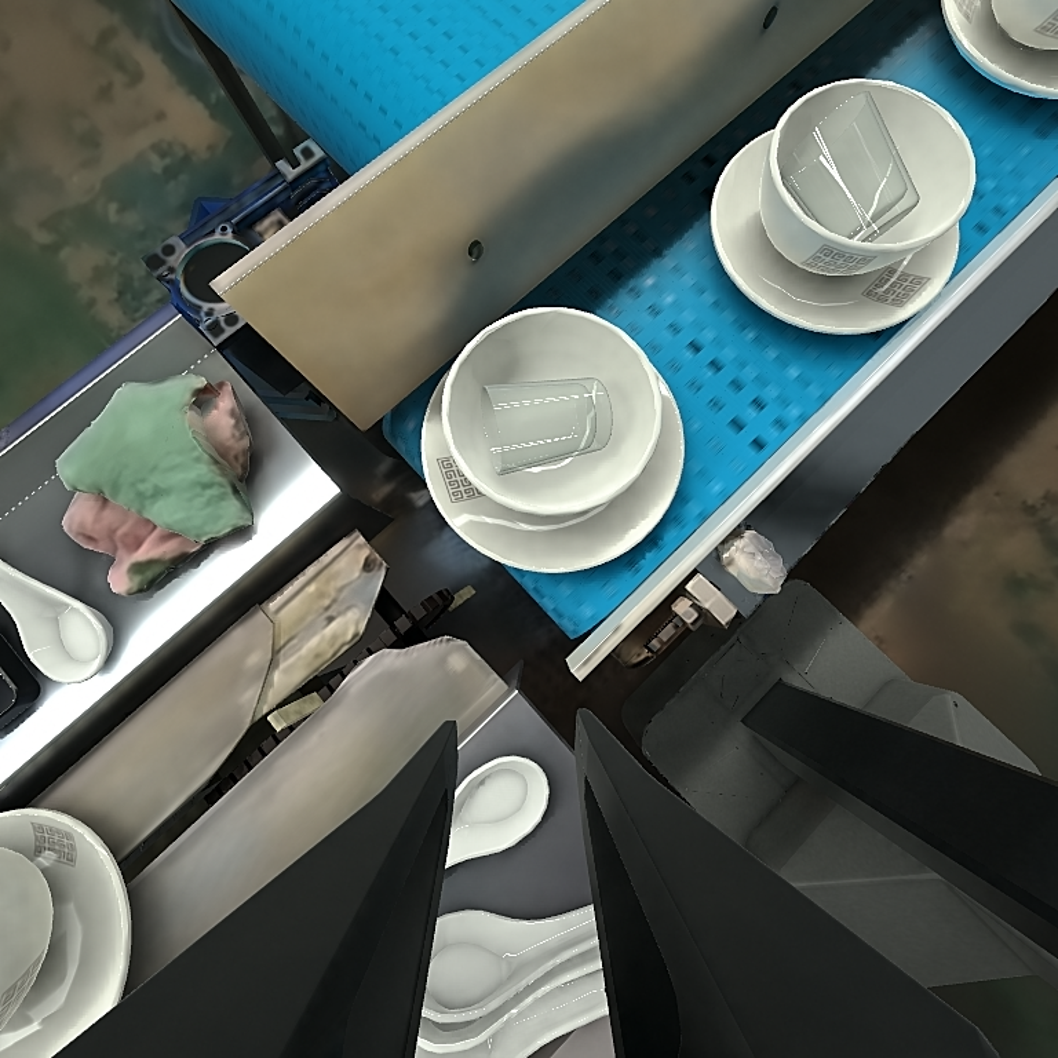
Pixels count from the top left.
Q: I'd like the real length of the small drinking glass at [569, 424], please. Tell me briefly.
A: 7.5 centimeters or so.
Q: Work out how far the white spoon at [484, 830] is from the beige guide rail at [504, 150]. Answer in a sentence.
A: I'd say 34.5 centimeters.
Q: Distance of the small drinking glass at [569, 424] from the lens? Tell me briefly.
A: Estimated at 20.5 centimeters.
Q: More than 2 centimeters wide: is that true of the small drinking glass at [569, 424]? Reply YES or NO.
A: YES
